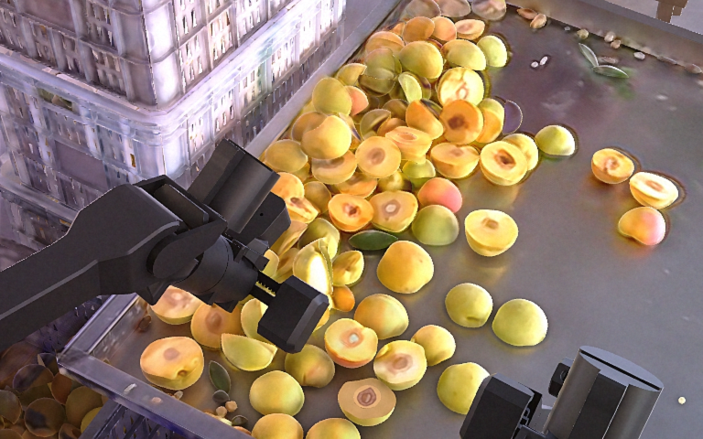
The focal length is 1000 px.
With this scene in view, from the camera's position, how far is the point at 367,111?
4.815 ft

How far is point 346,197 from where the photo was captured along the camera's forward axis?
1.35m

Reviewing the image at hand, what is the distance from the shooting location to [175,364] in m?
1.14

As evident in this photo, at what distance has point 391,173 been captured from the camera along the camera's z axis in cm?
135.2

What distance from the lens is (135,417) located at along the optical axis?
4.645 ft

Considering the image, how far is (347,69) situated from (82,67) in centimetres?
40.0

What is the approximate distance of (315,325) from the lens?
904 millimetres

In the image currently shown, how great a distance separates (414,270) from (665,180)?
1.342 ft

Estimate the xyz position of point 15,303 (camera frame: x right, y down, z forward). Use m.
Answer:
(-0.233, 0.058, 0.691)

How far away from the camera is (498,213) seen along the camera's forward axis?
133.4 centimetres

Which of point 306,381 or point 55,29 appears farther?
point 55,29

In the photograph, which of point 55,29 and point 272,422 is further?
point 55,29

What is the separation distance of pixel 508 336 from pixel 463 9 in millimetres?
677

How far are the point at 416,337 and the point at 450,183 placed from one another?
10.69 inches

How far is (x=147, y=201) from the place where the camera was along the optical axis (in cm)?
76.8

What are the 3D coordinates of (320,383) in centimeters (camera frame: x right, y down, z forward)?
(-3.6, 19.3, 116.9)

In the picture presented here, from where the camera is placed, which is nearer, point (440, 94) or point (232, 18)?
point (232, 18)

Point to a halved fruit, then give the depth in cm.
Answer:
(360,343), 117.9 cm
